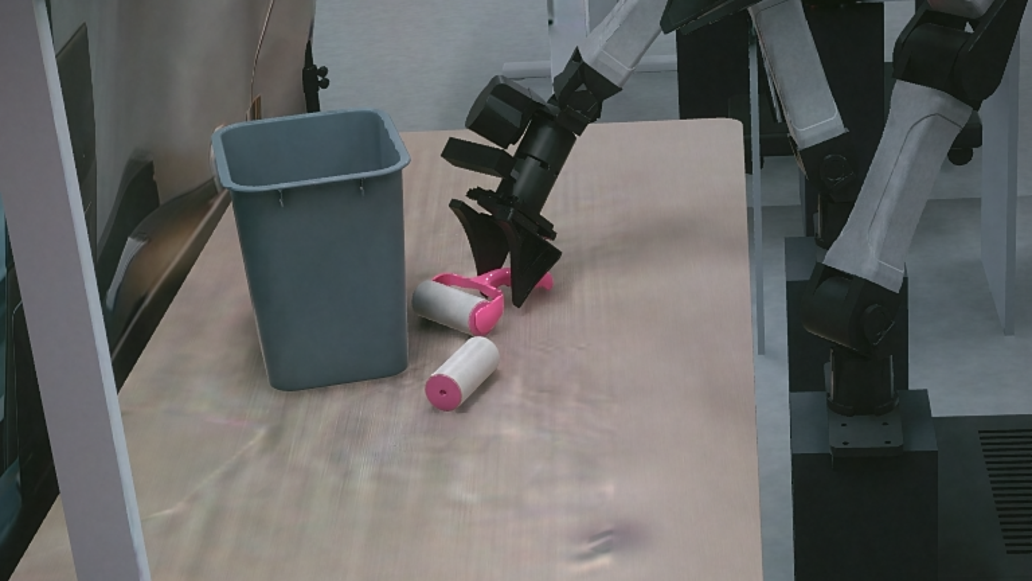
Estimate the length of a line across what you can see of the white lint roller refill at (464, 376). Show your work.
Actual size ≈ 4.3 cm
Edges: (447, 359), (476, 388)
Size in the image = √((476 − 447)² + (388 − 359)²) = 41 px
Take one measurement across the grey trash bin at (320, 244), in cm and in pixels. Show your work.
Actual size ≈ 17.1 cm
Edges: (243, 260), (404, 236)
Size in the image = √((404 − 243)² + (260 − 236)²) = 163 px
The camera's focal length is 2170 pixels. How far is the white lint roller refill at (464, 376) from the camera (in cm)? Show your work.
Distance from the camera = focal length × actual size ÷ size in the image = 2170 × 4.3 ÷ 41 = 227.6 cm
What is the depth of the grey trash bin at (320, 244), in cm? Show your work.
Distance from the camera = focal length × actual size ÷ size in the image = 2170 × 17.1 ÷ 163 = 227.7 cm
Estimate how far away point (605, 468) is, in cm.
211.6
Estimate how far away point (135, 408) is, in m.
2.329
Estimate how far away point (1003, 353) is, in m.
4.056
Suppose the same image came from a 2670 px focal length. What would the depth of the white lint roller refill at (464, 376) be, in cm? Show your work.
Distance from the camera = focal length × actual size ÷ size in the image = 2670 × 4.3 ÷ 41 = 280.0 cm
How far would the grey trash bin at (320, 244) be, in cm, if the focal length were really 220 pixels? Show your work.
Distance from the camera = focal length × actual size ÷ size in the image = 220 × 17.1 ÷ 163 = 23.1 cm
